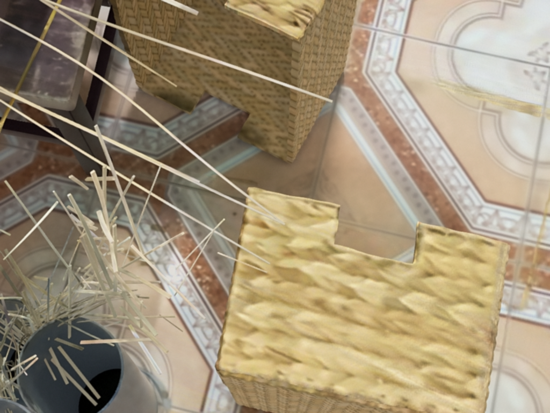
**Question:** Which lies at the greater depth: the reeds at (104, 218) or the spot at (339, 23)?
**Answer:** the spot at (339, 23)

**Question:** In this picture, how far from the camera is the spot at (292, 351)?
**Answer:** 37 inches

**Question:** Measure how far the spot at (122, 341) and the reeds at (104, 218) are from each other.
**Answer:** 7 inches

